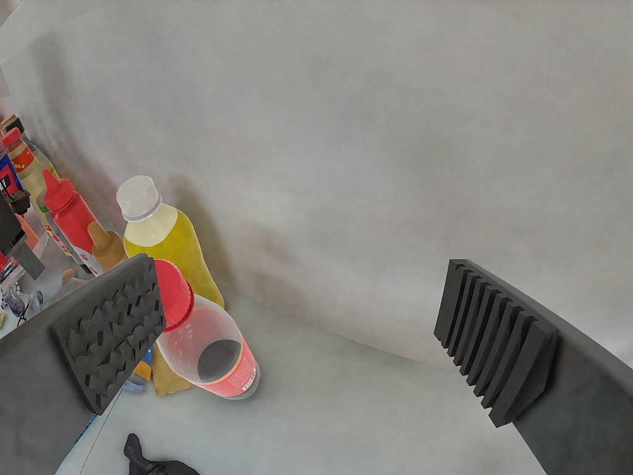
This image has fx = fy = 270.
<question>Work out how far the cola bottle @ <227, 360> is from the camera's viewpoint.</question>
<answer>Approx. 154 mm</answer>
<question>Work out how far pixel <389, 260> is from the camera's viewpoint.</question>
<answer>Approx. 191 mm</answer>
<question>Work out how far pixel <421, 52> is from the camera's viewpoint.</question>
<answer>Approx. 89 mm</answer>
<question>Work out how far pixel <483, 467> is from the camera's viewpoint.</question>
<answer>Approx. 214 mm</answer>
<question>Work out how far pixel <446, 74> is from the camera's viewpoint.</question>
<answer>Approx. 92 mm</answer>
